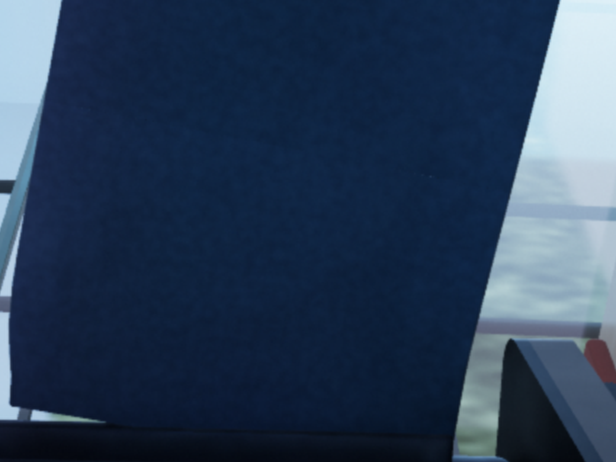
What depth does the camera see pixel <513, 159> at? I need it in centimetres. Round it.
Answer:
13 centimetres
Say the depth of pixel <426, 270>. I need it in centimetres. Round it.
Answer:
14 centimetres
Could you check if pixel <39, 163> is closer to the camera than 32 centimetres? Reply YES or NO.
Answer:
YES
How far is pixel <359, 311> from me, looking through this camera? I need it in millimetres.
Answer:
137 millimetres
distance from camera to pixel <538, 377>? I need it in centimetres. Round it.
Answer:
14 centimetres
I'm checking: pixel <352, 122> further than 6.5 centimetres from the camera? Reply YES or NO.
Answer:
YES
